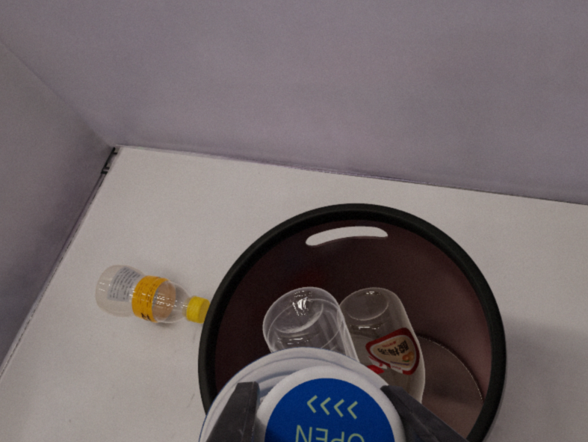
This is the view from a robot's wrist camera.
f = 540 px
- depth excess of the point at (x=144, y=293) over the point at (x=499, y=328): 34 cm
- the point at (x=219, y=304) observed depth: 39 cm
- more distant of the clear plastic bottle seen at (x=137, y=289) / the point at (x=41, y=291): the point at (x=41, y=291)
